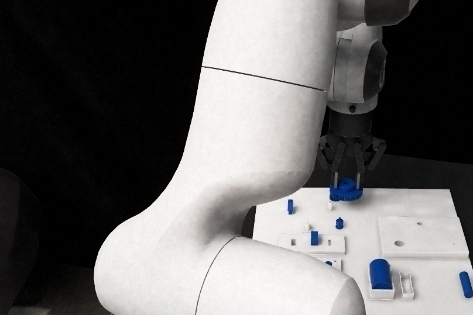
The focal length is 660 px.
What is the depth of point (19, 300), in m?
2.187
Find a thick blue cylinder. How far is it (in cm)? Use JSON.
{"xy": [379, 265], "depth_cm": 108.1}
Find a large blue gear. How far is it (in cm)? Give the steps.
Location: (343, 186)
Edge pixels: (329, 189), (362, 189)
Apparent size = 362 - 329 = 33 px
Actual size: about 6.2 cm
Depth = focal length * actual size / apparent size = 660 * 6.2 / 33 = 124.0 cm
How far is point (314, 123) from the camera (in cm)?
53.9
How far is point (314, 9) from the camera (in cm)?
51.1
